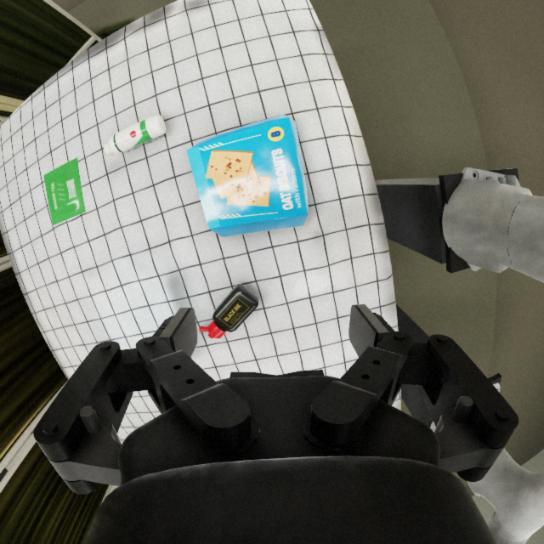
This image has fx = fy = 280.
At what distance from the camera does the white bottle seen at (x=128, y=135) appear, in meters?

0.333 m

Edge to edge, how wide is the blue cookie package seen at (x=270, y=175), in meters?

0.142 m

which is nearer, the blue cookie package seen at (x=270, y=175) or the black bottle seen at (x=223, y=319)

the blue cookie package

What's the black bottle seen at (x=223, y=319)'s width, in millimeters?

45 mm

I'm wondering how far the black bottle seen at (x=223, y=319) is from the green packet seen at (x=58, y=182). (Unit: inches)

15.1 in

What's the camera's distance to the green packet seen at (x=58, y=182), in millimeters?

373 mm

